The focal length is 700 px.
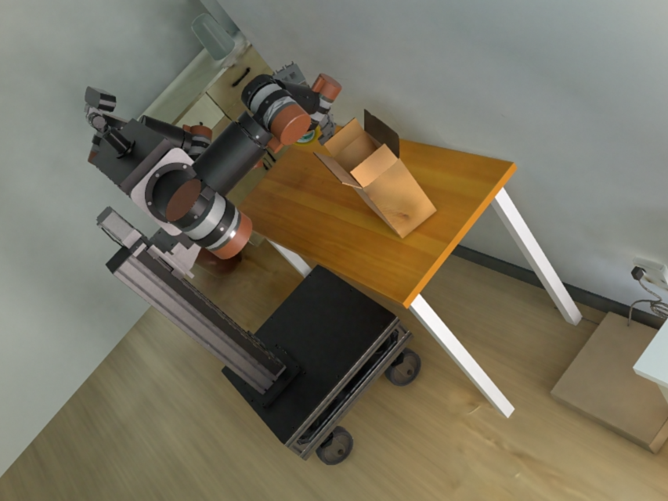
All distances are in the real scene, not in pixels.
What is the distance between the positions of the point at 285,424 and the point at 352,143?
95.6 centimetres

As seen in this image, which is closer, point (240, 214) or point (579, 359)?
point (240, 214)

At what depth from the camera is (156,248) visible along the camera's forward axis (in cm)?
202.2

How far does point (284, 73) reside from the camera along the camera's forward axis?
6.592 ft

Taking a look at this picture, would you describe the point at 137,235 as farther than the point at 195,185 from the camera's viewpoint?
Yes

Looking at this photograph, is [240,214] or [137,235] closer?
[240,214]

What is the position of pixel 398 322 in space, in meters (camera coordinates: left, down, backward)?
(-0.218, 0.244, -2.378)

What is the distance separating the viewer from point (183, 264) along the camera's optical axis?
2.099m

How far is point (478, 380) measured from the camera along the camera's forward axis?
2173mm

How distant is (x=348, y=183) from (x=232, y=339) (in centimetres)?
73.1

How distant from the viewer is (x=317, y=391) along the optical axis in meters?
2.342

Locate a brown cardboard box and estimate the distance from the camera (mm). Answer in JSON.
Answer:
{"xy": [375, 153], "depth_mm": 1830}

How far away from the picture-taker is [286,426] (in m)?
2.321

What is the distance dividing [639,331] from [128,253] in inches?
61.28

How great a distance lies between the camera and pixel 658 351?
4.508 feet

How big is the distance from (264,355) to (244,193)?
1.448 meters

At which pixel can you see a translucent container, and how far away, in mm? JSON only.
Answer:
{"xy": [220, 45], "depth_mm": 3408}

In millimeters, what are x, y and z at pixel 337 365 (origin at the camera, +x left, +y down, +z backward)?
(-10, 385, -2366)

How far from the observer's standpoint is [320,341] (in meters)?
2.481
